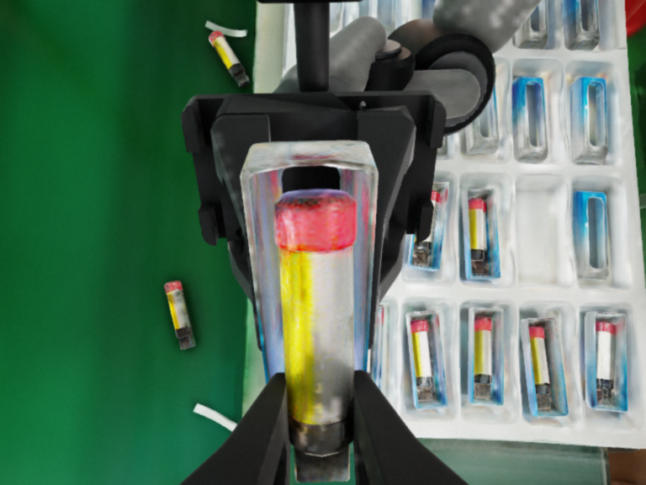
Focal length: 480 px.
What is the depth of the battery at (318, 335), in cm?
10.1
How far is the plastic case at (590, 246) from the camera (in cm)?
42.1
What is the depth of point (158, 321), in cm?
49.3
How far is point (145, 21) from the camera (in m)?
0.56
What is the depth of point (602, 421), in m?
0.41
